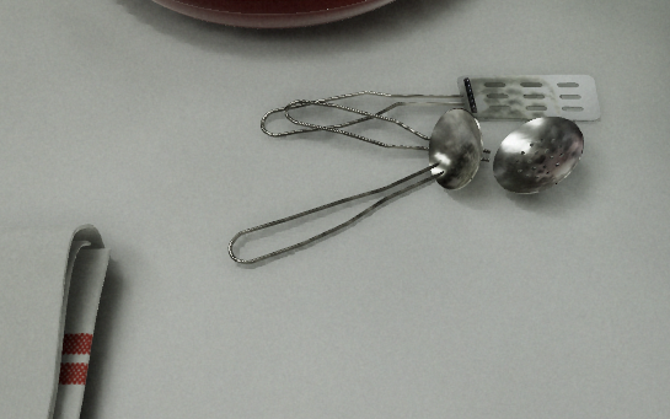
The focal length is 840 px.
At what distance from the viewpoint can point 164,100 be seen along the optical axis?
454 millimetres

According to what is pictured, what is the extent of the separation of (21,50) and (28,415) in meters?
0.226

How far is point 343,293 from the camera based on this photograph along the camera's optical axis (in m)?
0.379

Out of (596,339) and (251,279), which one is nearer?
(596,339)

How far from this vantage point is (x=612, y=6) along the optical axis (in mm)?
475

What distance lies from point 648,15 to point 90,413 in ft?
1.171

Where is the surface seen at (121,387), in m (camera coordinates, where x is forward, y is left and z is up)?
(0.361, 0.089, -0.075)

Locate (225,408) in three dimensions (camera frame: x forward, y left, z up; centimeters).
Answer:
(35.1, 4.5, -8.3)

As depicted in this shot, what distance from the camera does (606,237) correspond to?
0.386 meters

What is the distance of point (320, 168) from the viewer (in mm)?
421

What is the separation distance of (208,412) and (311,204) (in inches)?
4.41

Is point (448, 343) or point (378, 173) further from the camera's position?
point (378, 173)

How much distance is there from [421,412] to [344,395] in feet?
0.108

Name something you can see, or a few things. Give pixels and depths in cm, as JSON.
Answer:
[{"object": "silver slotted spoon", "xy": [573, 152], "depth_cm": 39.2}, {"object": "small steel turner", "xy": [475, 105], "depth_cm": 43.3}, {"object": "small steel ladle", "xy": [454, 165], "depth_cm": 41.0}]

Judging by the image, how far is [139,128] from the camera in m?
0.444

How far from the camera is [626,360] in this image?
34.9cm

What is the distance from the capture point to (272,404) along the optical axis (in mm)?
351

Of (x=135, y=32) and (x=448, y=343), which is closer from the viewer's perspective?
(x=448, y=343)
